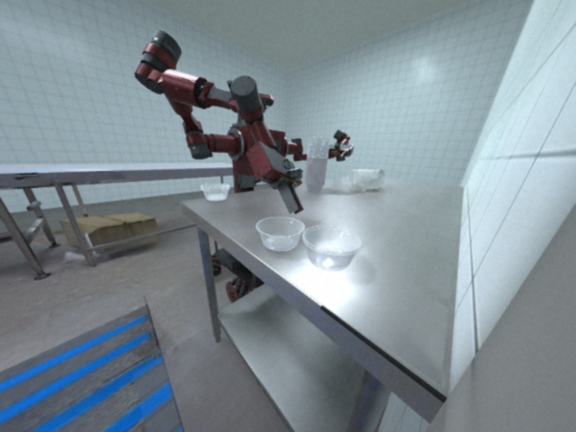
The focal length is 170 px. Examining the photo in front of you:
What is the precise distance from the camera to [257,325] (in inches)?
32.25

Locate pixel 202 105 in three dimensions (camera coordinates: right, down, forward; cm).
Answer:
(-23.7, -30.7, 47.7)

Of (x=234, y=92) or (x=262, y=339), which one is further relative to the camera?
(x=262, y=339)

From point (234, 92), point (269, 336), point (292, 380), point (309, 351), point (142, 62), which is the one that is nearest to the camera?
point (234, 92)

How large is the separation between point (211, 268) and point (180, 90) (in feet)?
2.12

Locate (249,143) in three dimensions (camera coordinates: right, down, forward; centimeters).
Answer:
(-22.0, -41.6, 98.3)

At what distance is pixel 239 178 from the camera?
125.9 centimetres

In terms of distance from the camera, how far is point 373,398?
0.25 meters

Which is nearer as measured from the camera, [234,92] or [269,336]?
[234,92]

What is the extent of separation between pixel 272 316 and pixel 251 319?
103 mm

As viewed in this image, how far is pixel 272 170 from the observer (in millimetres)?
359

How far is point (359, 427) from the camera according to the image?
0.925ft

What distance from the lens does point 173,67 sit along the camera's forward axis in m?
0.50

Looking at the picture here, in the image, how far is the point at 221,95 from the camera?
1.444ft

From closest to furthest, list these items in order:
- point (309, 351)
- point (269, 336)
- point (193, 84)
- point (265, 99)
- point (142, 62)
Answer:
point (193, 84) < point (142, 62) < point (309, 351) < point (269, 336) < point (265, 99)

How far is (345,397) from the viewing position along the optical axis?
1.936 ft

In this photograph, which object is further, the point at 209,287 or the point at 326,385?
the point at 209,287

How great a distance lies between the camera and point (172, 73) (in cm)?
43.8

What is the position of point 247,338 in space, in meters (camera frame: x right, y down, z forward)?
(-0.178, 0.545, 0.758)

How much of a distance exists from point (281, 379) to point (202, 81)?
99.0cm

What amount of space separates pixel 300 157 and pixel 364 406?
1.36 metres

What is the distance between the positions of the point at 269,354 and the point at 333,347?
0.28m
